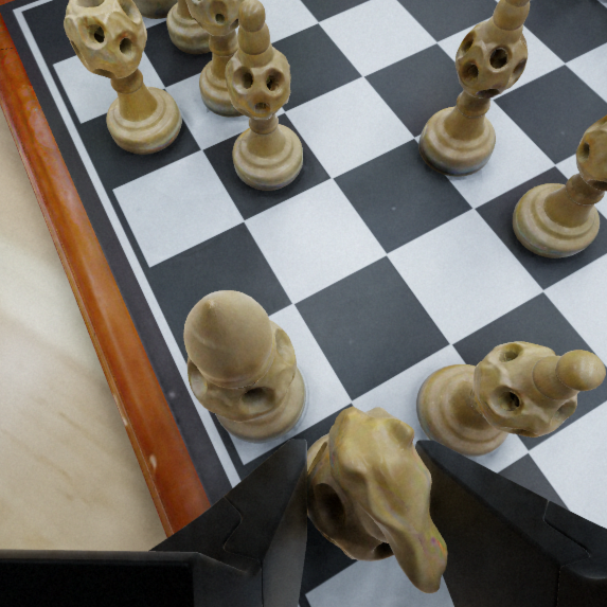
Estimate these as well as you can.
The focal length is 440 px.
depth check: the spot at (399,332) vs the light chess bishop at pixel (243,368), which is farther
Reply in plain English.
From the camera's viewpoint, the farther of the spot at (399,332) and the light chess bishop at pixel (243,368) is the spot at (399,332).
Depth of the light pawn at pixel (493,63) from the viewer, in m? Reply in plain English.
In camera coordinates, the light pawn at pixel (493,63) has a depth of 0.144 m.
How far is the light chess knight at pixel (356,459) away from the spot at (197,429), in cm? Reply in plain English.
The light chess knight at pixel (356,459) and the spot at (197,429) sit about 9.9 cm from each other.
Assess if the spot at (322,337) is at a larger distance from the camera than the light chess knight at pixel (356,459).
Yes
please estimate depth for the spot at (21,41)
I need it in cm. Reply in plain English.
The z-distance from the camera to the spot at (21,41) is 20.5 cm.
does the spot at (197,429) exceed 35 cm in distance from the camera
No
